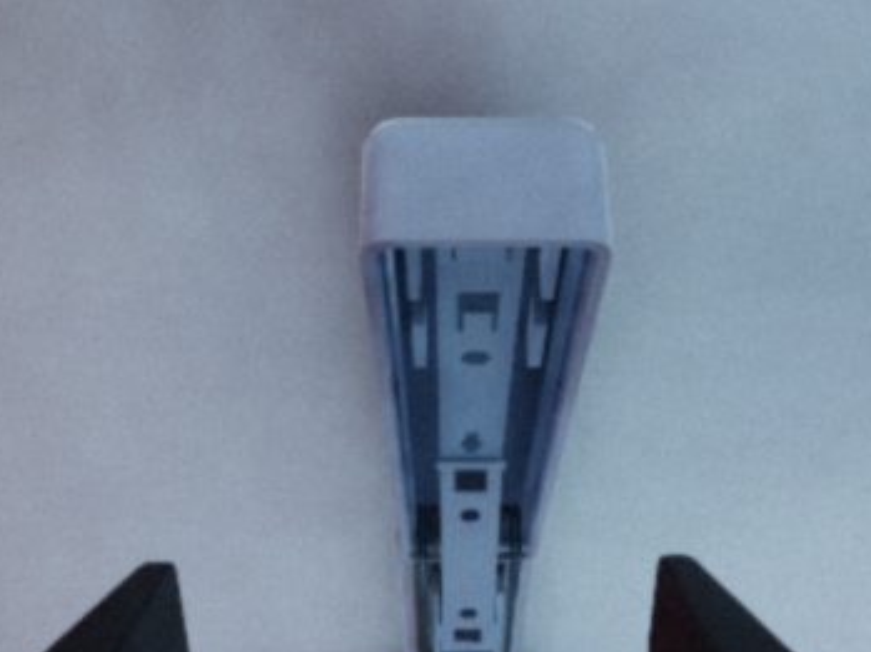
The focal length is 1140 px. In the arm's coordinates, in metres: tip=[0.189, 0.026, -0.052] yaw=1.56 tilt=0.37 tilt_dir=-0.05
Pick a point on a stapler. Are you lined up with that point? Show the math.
Stapler: pixel (475, 445)
Where the gripper would land: (424, 354)
Gap right in the image ≈ 0.006 m
Gap up in the image ≈ -0.039 m
Image right, in the arm's axes = (cos(yaw), sin(yaw)) = (cos(1.56), sin(1.56)) = (0.011, 1.000)
Image up, in the arm's axes = (-sin(yaw), cos(yaw)) = (-1.000, 0.011)
Move = gap right × image right + gap up × image up = 0.006 × (0.011, 1.000) + (-0.039) × (-1.000, 0.011) = (0.039, 0.006) m
Target = tip + move = (0.189, 0.026) + (0.039, 0.006) = (0.228, 0.032) m
Length of the move = √(0.039² + 0.006²) = 0.039 m
Lined up (within 0.02 m)? 0.039 ≥ 0.02, so no
